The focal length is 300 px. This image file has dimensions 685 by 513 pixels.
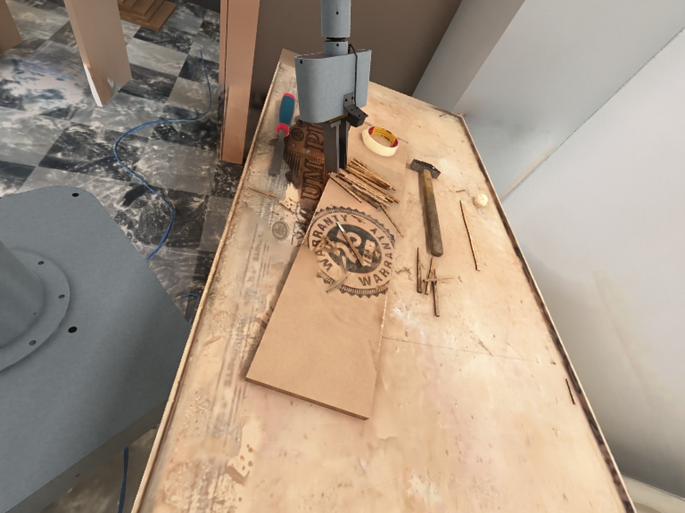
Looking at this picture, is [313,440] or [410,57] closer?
[313,440]

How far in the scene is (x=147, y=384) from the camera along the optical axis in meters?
0.53

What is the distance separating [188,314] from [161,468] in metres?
0.74

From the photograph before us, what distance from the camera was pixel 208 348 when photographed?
0.36 m

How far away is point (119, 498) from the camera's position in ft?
2.21

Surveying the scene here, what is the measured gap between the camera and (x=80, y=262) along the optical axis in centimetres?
60.2

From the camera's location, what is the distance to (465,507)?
0.36 meters

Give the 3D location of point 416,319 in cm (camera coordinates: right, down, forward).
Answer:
(12.2, 10.4, 49.4)

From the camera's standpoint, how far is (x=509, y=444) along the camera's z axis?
0.42 meters

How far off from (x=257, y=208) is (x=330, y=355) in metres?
0.28

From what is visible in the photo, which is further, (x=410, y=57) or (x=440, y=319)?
(x=410, y=57)

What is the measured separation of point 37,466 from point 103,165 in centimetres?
110.3

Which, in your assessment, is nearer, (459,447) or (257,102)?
(459,447)

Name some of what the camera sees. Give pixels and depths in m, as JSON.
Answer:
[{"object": "flat wooden board", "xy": [301, 352], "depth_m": 0.380}, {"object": "wooden handled hammer", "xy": [422, 169], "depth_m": 0.750}, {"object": "masking tape roll", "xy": [394, 144], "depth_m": 0.747}]

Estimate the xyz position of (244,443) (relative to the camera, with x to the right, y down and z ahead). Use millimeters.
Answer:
(-105, 201, 322)

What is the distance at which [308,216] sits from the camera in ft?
1.78

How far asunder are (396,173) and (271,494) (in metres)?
0.62

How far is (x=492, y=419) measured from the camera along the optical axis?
1.434 ft
